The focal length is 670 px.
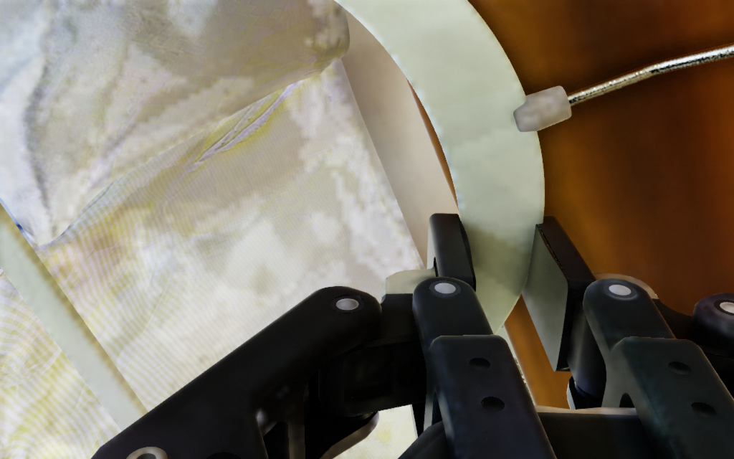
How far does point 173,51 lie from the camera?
0.734 m

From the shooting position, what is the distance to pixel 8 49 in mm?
594

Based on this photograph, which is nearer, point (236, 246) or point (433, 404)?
point (433, 404)

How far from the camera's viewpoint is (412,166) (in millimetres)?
1502

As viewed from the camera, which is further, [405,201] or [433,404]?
[405,201]

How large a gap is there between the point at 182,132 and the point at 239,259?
28.7 centimetres

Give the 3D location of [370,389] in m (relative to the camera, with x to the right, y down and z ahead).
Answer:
(0.001, 0.029, 0.123)

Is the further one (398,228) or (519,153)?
(398,228)

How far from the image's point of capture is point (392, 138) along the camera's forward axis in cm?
148.0

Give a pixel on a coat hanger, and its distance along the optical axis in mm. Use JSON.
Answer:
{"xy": [465, 81], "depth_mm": 145}

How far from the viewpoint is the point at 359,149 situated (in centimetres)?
130.0

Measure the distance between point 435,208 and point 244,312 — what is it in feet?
2.207

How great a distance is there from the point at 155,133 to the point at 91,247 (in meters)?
0.148

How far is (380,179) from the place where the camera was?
1.345m

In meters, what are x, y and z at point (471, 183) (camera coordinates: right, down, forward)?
(0.024, -0.011, 0.156)

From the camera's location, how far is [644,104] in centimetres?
15.5

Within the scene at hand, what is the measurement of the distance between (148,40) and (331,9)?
38.2cm

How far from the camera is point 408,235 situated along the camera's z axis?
1441 mm
